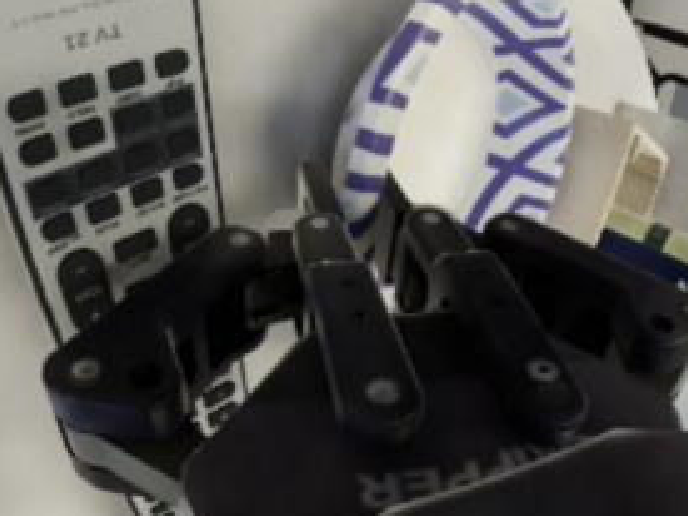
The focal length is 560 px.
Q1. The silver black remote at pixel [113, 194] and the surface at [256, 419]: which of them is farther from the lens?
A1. The silver black remote at pixel [113, 194]

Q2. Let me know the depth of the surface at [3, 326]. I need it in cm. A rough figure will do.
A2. 12 cm

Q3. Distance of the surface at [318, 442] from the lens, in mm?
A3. 76 mm

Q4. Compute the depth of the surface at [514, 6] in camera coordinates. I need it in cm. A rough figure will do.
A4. 19 cm

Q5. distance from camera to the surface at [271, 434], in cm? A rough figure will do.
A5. 8 cm

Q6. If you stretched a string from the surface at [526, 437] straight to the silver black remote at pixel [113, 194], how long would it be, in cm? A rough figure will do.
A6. 9 cm

